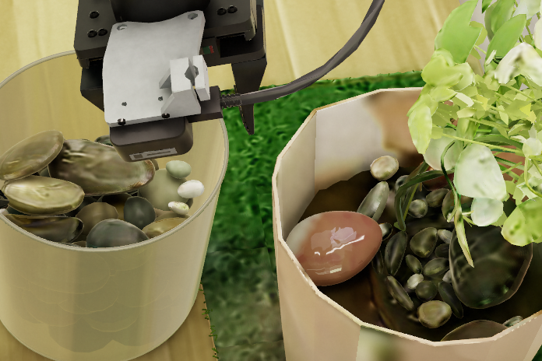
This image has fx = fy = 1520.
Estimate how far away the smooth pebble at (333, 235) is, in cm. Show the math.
Physical size ≈ 4.9 cm
Edge pixels: (318, 214), (359, 272)
Size in the image = √((359 − 318)² + (272 − 214)²) = 71 px
Depth = focal length × physical size ÷ size in the image = 1520 × 4.9 ÷ 71 = 104.9 cm
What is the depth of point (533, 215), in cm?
87.0
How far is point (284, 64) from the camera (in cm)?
125.5
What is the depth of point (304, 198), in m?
1.03
